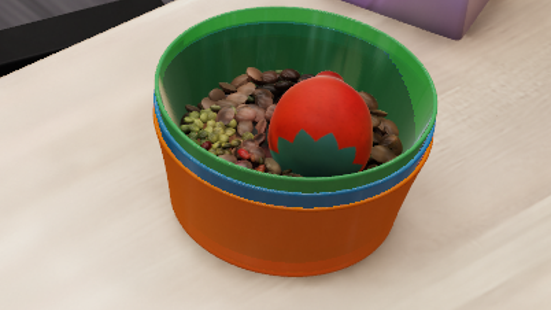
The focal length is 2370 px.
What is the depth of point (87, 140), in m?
1.070
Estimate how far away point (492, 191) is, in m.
1.057
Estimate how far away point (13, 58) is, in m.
2.591
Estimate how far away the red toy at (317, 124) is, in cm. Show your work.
Real span ≈ 4.3 cm
Edges: (270, 124), (372, 124)
Span in pixels = 372 - 270 = 102 px
Distance from the camera = focal length · real span / span in pixels = 2370 · 4.3 / 102 = 99.9 cm
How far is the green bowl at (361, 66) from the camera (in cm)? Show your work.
Real span ≈ 12.0 cm
Edges: (154, 88), (437, 110)
Span in pixels = √((437 - 154)² + (110 - 88)²) = 284 px
Distance from the camera = focal length · real span / span in pixels = 2370 · 12.0 / 284 = 100.1 cm
